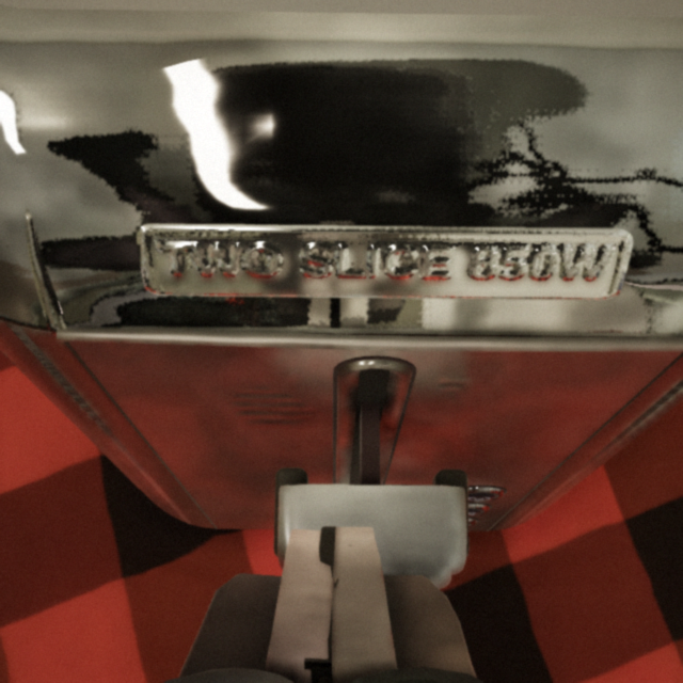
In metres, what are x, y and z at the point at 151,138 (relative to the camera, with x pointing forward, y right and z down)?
(0.083, -0.021, -0.022)

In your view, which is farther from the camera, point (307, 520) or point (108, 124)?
point (307, 520)

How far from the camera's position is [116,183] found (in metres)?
0.085

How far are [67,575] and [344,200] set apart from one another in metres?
0.204

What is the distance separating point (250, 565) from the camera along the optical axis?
0.248 meters

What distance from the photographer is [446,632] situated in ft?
0.237

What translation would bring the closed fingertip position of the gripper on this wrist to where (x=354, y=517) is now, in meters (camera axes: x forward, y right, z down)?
(0.018, 0.003, -0.007)

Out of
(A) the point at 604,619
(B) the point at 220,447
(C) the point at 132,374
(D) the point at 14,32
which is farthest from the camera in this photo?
(A) the point at 604,619

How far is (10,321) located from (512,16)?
0.070 meters

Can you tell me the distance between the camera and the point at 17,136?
0.274 ft

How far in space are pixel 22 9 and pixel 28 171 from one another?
0.018 metres

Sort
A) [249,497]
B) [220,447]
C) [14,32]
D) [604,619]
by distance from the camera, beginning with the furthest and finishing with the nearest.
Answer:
[604,619], [249,497], [220,447], [14,32]

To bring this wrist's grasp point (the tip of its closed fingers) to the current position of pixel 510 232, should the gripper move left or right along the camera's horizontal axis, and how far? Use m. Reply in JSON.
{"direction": "right", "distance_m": 0.020}

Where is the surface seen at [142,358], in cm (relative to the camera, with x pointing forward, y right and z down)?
(10.4, -2.7, 0.2)

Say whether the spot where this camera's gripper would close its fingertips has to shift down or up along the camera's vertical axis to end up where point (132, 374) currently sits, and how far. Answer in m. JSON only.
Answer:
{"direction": "up", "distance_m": 0.027}

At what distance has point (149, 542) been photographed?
250 mm

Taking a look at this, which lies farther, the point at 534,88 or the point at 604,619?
the point at 604,619

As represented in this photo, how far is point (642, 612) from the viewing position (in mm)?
245

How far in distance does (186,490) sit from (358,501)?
78mm

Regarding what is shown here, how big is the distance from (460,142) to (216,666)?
0.189ft

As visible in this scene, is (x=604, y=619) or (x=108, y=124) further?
(x=604, y=619)

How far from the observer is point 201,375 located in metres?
0.109

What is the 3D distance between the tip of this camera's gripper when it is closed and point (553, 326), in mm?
44

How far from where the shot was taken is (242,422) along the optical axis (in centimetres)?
13.0

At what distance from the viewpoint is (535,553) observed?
0.819 feet

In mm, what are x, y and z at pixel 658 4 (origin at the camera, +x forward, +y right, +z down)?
(85, 35, -37)

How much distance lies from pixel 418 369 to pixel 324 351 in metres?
0.014
